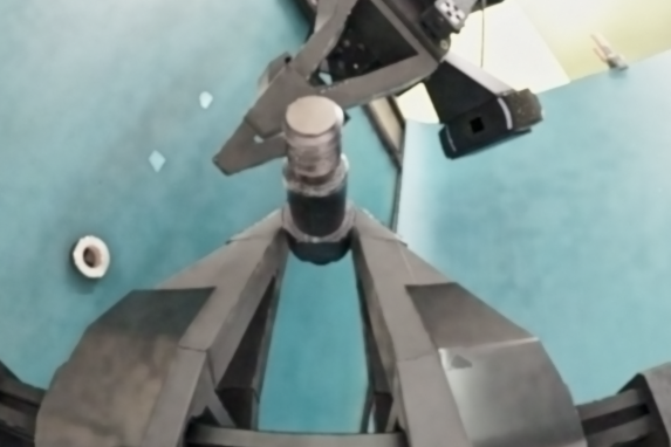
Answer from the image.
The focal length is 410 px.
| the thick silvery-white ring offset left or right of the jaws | left: 150 mm |
